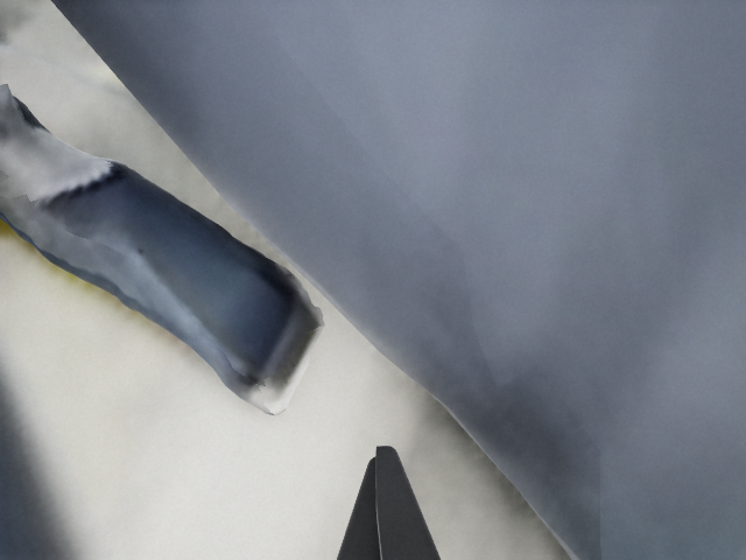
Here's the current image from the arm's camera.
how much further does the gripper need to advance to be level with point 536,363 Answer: 2cm.
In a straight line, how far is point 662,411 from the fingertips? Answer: 6cm.
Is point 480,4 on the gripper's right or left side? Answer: Right.
